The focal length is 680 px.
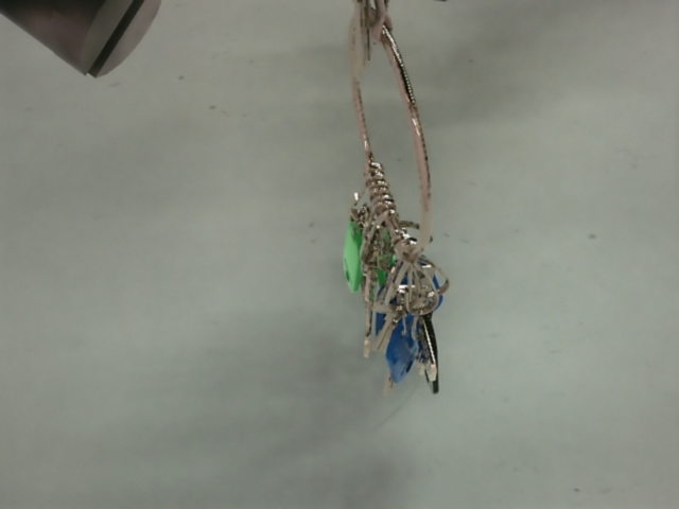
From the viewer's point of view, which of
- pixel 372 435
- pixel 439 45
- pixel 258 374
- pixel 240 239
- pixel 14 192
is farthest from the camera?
pixel 439 45

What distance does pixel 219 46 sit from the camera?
537 millimetres

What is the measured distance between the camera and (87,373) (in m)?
0.354

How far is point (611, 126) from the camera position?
0.448 metres

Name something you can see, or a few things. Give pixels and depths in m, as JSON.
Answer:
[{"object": "metal keyring", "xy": [392, 223], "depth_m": 0.253}]

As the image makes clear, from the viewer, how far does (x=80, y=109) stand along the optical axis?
0.497 m

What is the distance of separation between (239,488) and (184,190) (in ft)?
0.663

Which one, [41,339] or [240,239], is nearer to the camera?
[41,339]

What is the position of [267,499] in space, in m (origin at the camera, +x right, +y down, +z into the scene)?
(-0.032, 0.111, 0.306)

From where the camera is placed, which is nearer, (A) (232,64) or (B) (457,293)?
(B) (457,293)

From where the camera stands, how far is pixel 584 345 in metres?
0.346

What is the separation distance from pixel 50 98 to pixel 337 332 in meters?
0.306

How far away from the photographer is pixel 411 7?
554 mm

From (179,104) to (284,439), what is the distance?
27.5cm

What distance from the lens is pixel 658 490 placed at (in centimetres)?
29.8

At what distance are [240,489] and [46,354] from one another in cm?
13.5

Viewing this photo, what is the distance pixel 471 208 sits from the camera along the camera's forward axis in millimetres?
410

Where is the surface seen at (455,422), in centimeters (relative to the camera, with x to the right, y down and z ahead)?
(5.5, 8.0, 32.4)
